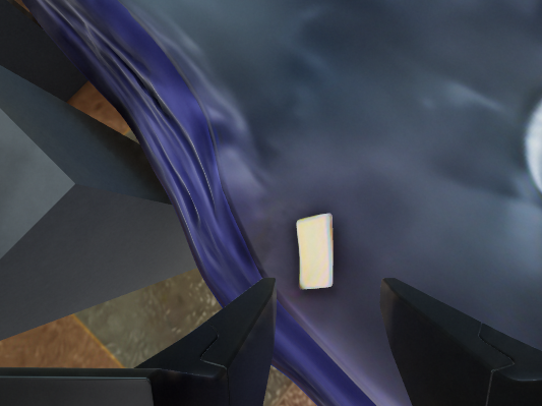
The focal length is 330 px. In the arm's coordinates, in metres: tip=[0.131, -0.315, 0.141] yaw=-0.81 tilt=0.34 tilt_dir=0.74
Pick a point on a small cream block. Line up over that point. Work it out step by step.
Small cream block: pixel (319, 263)
Spot straight below the gripper: (318, 275)
Offset right in the image ≈ 0.001 m
Offset up in the image ≈ 0.006 m
Image right, in the arm's axes = (cos(yaw), sin(yaw)) = (cos(-0.81), sin(-0.81)) = (0.689, -0.724)
Image up, in the arm's axes = (-sin(yaw), cos(yaw)) = (0.724, 0.689)
Move = offset right · image right + offset up · image up = 0.001 · (0.689, -0.724) + 0.006 · (0.724, 0.689) = (0.005, 0.003) m
Goal = tip + move = (0.131, -0.315) + (0.005, 0.003) = (0.136, -0.312) m
Distance to move = √(0.005² + 0.003²) = 0.006 m
Lined up already (within 0.02 m)? 0.006 < 0.02, so yes
